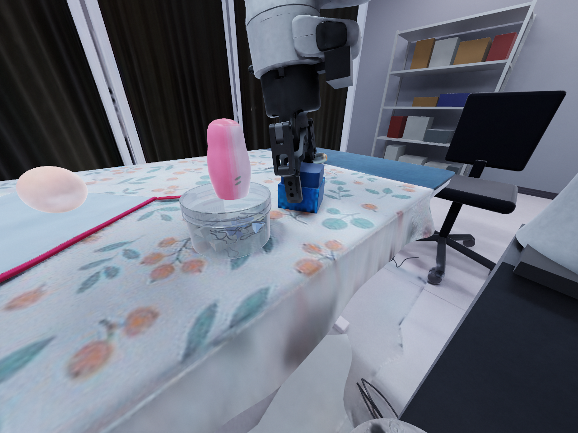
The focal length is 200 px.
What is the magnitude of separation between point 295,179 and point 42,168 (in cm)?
31.9

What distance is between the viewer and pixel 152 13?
0.662 m

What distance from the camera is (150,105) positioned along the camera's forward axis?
71.2cm

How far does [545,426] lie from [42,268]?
558 millimetres

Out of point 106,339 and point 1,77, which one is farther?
point 1,77

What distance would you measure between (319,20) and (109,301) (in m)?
0.320

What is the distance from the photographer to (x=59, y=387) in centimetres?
11.2

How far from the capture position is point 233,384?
151mm

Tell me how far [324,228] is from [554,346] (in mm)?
257

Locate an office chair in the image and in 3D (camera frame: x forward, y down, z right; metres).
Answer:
(495,143), at (1.303, -0.473, 1.331)

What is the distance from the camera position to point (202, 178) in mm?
446

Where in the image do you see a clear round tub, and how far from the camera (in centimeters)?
(237, 243), 19.9 centimeters

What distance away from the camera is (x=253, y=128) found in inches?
45.09

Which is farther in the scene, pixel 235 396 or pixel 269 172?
pixel 269 172

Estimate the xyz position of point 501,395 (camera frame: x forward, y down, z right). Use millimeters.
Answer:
(253, 224, 266)

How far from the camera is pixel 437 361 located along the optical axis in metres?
0.309

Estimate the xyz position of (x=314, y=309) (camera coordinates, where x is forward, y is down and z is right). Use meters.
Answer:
(0.201, 0.092, 0.026)

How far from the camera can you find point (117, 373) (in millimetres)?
118

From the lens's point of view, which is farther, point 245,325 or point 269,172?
point 269,172
